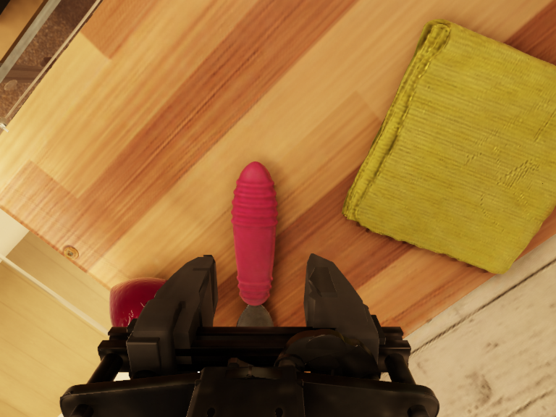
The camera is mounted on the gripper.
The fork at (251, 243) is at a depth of 17.0 centimetres.
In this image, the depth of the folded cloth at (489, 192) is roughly 17.0 centimetres.
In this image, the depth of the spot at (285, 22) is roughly 15.0 centimetres.
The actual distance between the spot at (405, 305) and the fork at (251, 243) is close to 10.7 centimetres.
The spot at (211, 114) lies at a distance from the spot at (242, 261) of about 7.7 centimetres.
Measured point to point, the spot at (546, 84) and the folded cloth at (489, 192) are 5.4 centimetres apart.
